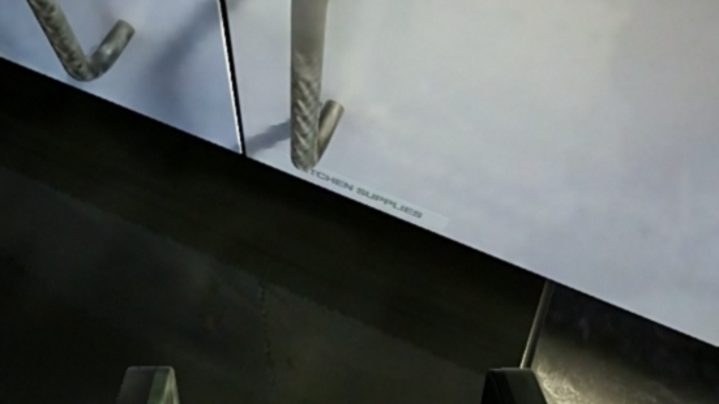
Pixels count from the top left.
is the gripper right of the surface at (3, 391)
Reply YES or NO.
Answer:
YES.
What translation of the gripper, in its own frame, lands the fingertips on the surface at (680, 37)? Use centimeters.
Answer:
In the end effector's frame, the offset from the fingertips to the surface at (680, 37) is 8.0 centimeters right, 4.0 centimeters up and 6.5 centimeters forward.
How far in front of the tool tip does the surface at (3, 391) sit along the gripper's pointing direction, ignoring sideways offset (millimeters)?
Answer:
That'd be 186 millimeters.
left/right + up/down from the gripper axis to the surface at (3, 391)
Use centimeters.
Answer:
Move the gripper 16.9 centimeters left and 19.8 centimeters down.
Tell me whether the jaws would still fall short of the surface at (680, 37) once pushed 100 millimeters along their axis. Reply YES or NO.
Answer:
NO.
